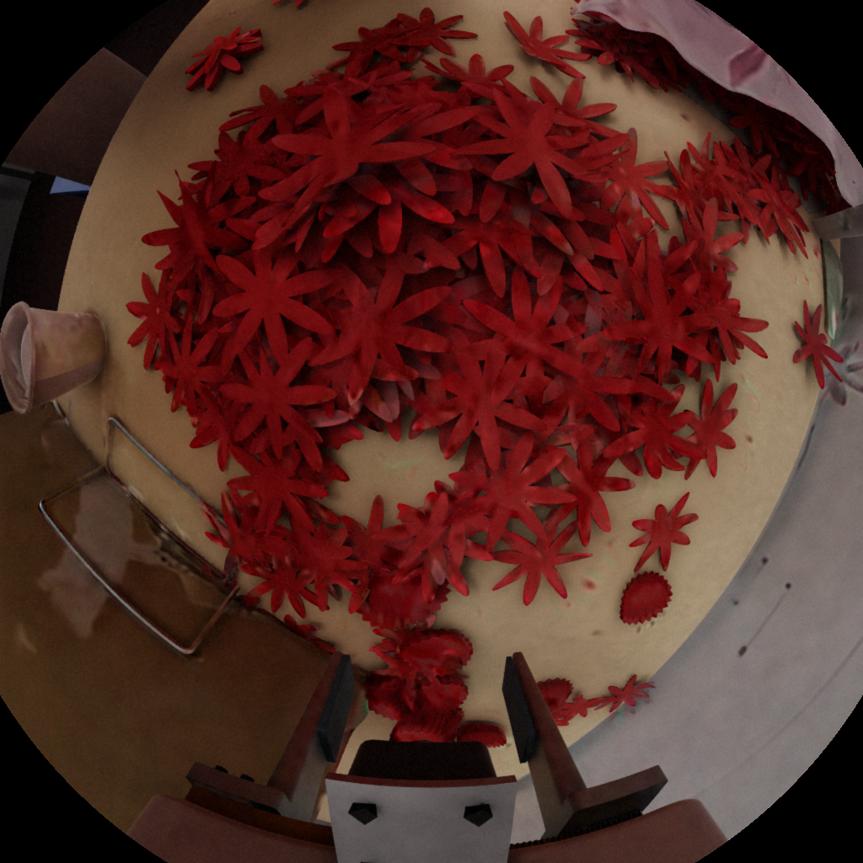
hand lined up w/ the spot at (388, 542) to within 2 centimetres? no
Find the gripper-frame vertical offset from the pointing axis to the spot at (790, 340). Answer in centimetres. up: 16.3 centimetres
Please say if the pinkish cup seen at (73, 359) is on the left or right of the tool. left
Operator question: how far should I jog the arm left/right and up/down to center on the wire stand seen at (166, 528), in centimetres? left: 18.7 centimetres; up: 2.7 centimetres
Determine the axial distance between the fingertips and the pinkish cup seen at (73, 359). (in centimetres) roughly 2.6 centimetres
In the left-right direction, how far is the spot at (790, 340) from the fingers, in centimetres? right: 25.1 centimetres
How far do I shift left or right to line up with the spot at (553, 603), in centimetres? right: 7.9 centimetres
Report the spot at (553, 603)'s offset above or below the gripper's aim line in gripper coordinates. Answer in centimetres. down: 1.3 centimetres
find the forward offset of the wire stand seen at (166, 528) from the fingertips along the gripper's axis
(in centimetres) roughly 7.3 centimetres
